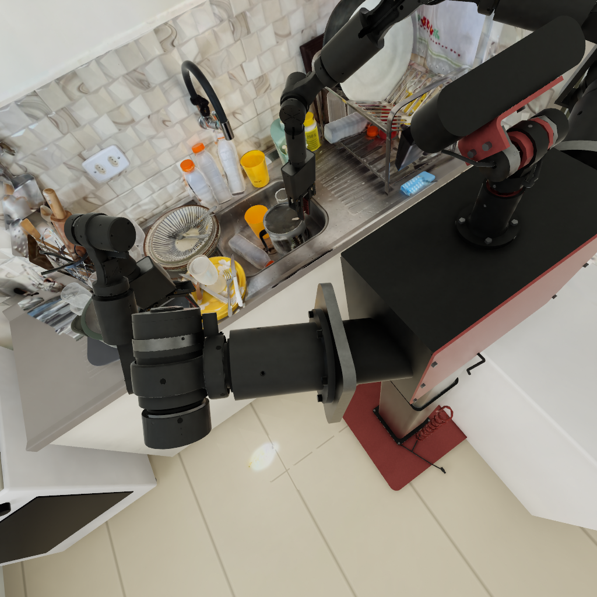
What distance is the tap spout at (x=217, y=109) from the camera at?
Approximately 83.0 cm.
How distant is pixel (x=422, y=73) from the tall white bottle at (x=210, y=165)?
Approximately 74.6 cm.
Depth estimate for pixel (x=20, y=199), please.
Approximately 99.0 cm.
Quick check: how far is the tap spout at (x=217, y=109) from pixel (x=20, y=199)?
Approximately 66.6 cm.
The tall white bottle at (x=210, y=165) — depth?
Approximately 116.9 cm.
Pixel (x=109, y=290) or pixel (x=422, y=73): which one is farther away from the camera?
Pixel (x=422, y=73).
